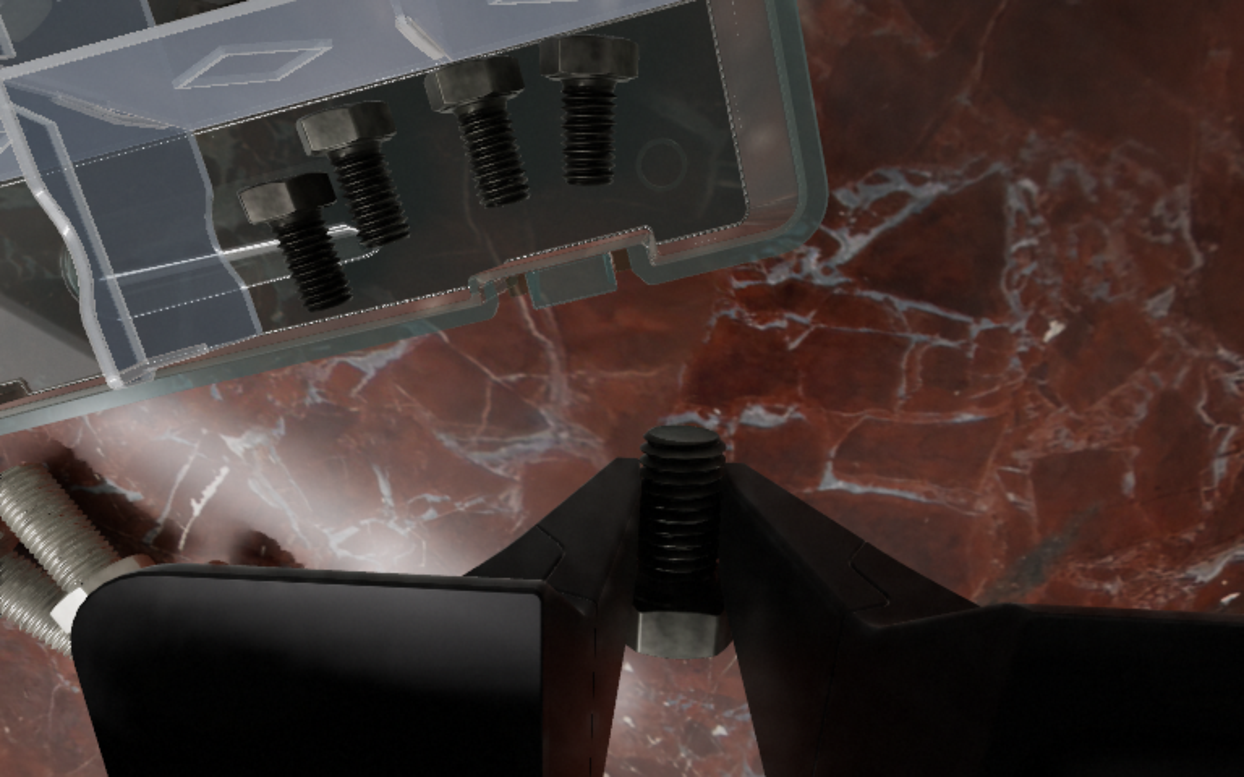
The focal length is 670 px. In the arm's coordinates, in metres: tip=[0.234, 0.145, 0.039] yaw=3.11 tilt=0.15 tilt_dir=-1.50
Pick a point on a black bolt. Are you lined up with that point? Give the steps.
Black bolt: pixel (366, 193)
Going straight down, the gripper lands at: (657, 392)
Gap right in the picture ≈ -0.076 m
Gap up in the picture ≈ 0.051 m
Picture right, in the arm's axes = (cos(yaw), sin(yaw)) = (cos(3.11), sin(3.11)) = (-1.000, 0.032)
Picture up, in the arm's axes = (-sin(yaw), cos(yaw)) = (-0.032, -1.000)
Move = gap right × picture right + gap up × picture up = -0.076 × (-1.000, 0.032) + 0.051 × (-0.032, -1.000) = (0.074, -0.053) m
New position = tip + move = (0.234, 0.145) + (0.074, -0.053) = (0.308, 0.092) m
Distance to move = √(0.074² + (-0.053)²) = 0.091 m
Lined up (within 0.02 m)? 0.091 ≥ 0.02, so no
